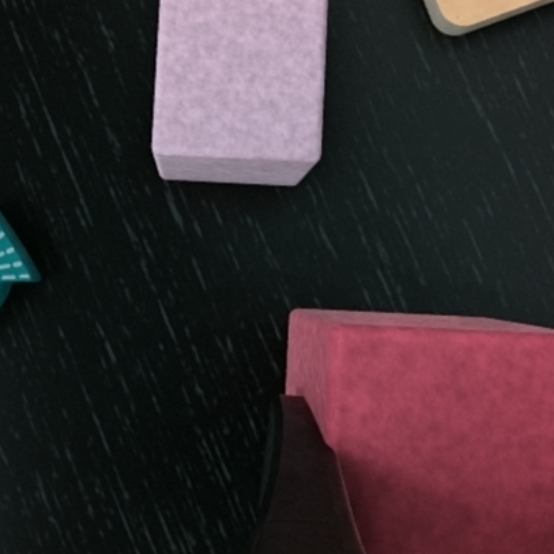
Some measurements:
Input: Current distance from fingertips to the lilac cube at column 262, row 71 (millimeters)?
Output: Around 78 millimetres to the lilac cube at column 262, row 71.
